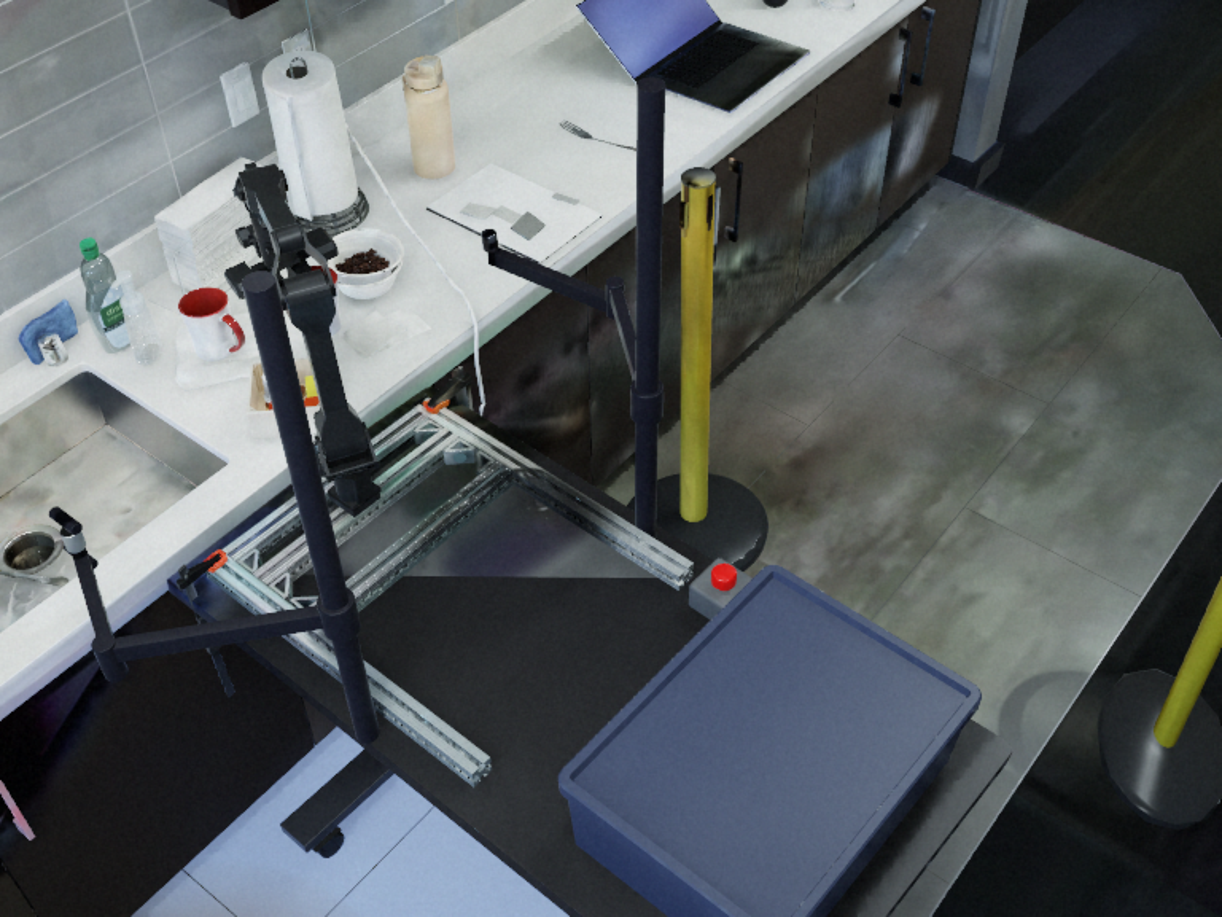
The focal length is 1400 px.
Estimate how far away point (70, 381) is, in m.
2.556
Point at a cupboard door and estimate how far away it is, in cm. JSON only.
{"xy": [853, 163], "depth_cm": 372.2}
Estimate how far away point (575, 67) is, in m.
3.256
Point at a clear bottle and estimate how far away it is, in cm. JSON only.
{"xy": [142, 339], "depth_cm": 250.3}
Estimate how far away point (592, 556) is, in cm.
227.2
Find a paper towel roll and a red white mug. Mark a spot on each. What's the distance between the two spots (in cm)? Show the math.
Paper towel roll: at (320, 161), depth ≈ 269.6 cm
Red white mug: at (198, 309), depth ≈ 254.2 cm
Offset in the image plane ≈ 35.8 cm
Depth offset = 269.6 - 254.2 = 15.4 cm
Straight-line distance = √(offset in the image plane² + depth offset²) = √(35.8² + 15.4²) = 39.0 cm
